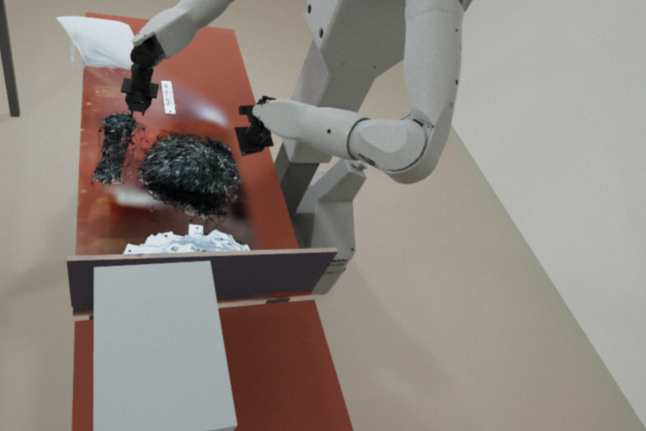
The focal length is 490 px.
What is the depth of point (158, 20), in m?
1.354
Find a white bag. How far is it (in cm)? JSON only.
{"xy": [109, 42], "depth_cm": 171.4}
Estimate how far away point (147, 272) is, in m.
0.968
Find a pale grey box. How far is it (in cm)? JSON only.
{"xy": [179, 370], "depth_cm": 86.1}
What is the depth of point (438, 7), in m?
0.984
